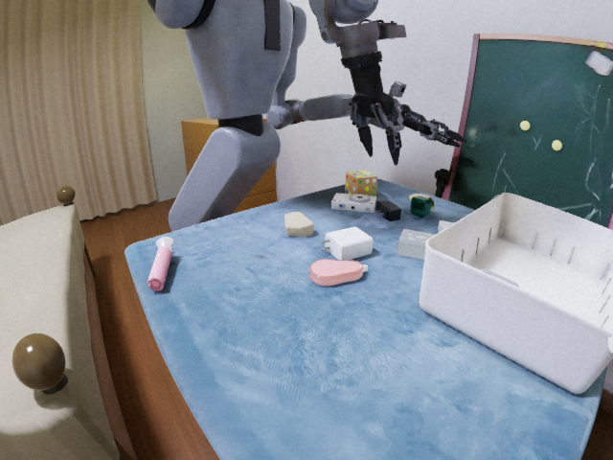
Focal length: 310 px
whether the black block at (382,207) is farther from the viewer than the white storage bin at (570,319)
Reply YES or NO.
Answer: YES.
Distance from the pink cylinder at (152,281) to the black block at (382,207)?
Answer: Approximately 443 millimetres.
Could you work out the distance between the white storage bin at (570,319) and the pink correction tape at (352,272)?
Answer: Approximately 275 millimetres.
Distance of the white charger plug at (343,245) from the lens?
Answer: Approximately 458 millimetres.
